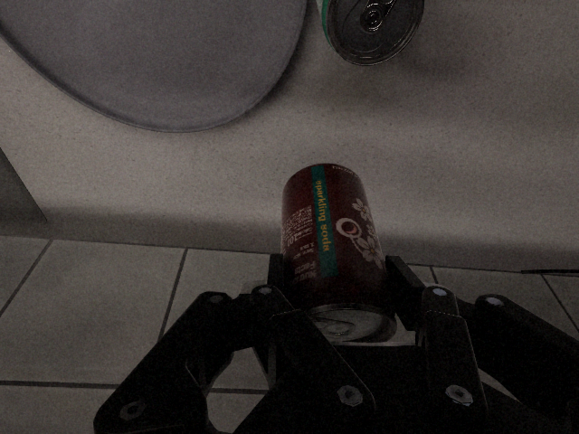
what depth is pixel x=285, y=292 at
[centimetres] Approximately 14.9 centimetres.
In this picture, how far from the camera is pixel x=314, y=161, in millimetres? That's 370 millimetres.
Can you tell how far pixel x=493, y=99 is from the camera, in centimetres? Around 31.3 centimetres.
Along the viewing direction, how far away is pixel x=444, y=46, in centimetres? 27.8 centimetres or so.
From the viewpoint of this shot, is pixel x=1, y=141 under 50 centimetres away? Yes
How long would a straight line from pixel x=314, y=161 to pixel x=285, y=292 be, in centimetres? Just about 24.6 centimetres.
